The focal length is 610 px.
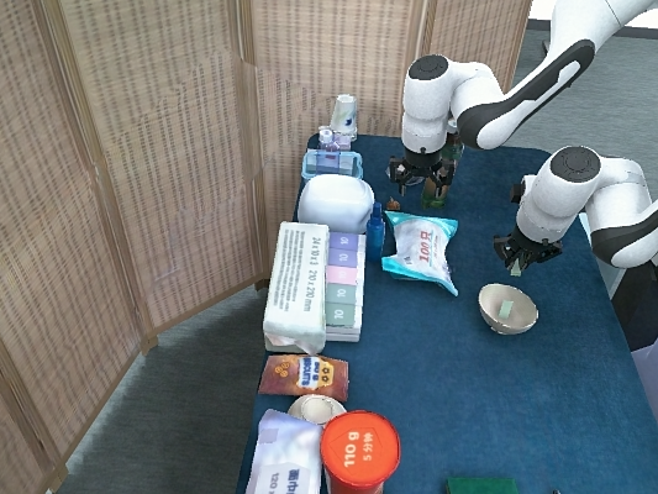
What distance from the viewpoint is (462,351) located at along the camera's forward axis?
1.167 meters

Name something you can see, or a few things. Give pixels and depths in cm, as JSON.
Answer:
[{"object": "long white tissue pack", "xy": [301, 298], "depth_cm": 114.9}, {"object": "snack bag", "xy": [287, 378], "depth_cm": 107.0}, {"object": "beige bowl", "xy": [522, 321], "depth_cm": 120.9}]

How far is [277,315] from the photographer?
1.111m

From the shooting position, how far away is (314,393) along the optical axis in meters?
1.057

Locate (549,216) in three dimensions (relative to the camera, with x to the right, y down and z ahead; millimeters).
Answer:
(359, -49, 984)

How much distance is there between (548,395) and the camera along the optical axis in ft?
3.600

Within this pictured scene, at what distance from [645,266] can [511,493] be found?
734 mm

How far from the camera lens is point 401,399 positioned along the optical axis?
1.078 meters

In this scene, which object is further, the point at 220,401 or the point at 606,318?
the point at 220,401

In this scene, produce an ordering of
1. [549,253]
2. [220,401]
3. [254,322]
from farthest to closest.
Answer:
1. [254,322]
2. [220,401]
3. [549,253]

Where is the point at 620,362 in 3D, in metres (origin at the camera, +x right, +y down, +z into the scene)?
(0.560, 0.222, 1.162)

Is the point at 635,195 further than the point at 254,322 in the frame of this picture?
No

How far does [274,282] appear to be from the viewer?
1.175m

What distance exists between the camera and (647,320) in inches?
55.94

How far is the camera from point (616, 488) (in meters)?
0.968

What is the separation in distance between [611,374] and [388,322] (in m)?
0.429

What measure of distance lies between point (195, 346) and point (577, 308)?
4.307ft

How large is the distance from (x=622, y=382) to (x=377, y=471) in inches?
21.92
